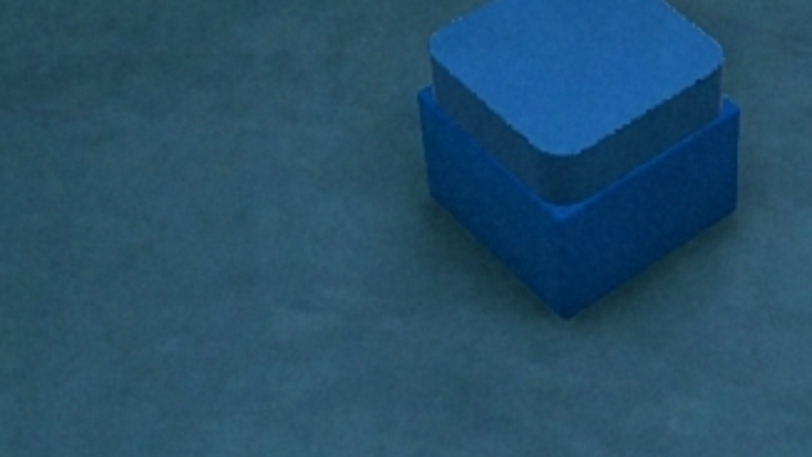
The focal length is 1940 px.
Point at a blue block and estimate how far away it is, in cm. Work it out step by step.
Pixel: (602, 167)
Edges: (496, 0), (664, 255)
Size in pixels = √((664 − 496)² + (255 − 0)²) = 305 px
Real size ≈ 8.3 cm
Distance = focal length × real size / size in pixels = 1940 × 8.3 / 305 = 52.8 cm
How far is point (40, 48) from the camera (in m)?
0.597
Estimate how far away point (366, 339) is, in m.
0.513
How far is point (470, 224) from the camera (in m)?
0.536
